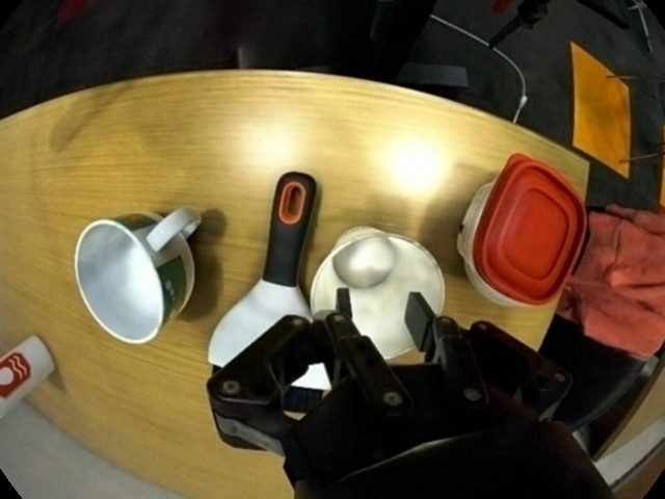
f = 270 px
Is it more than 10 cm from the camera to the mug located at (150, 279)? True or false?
True.
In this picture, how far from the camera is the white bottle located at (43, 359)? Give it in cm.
30.3 cm.
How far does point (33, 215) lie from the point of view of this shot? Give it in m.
0.259 m.
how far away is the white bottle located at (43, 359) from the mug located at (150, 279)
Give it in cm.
43.1 cm.
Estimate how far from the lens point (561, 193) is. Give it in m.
0.174 m.
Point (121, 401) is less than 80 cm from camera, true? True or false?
True.
